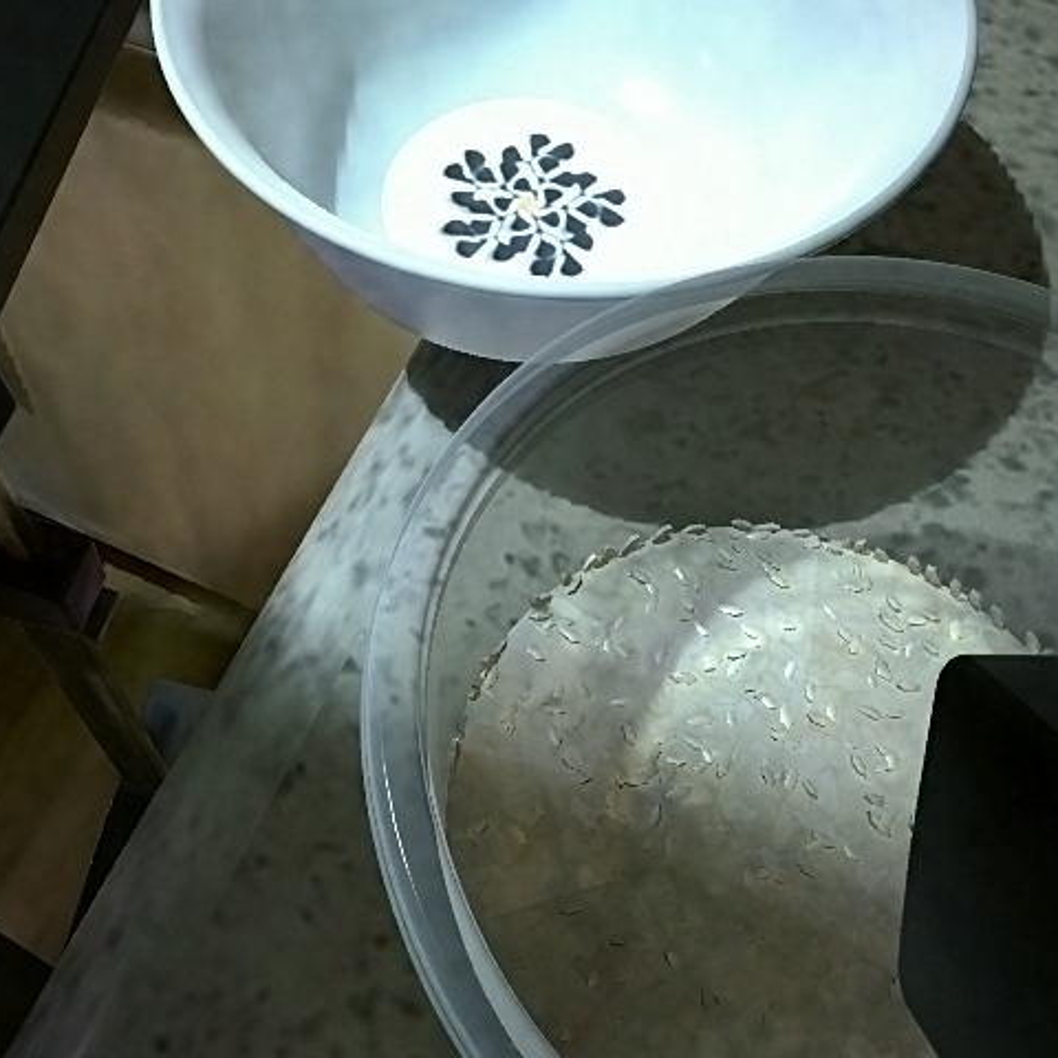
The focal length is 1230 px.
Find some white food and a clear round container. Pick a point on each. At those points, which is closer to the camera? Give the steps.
White food: at (878, 620), depth: about 22.0 cm
Clear round container: at (977, 366), depth: about 18.4 cm
Comparison: 18.4 < 22.0
Closer to the camera: clear round container
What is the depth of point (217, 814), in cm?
21.9
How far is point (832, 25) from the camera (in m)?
0.250
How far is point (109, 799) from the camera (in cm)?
110.2
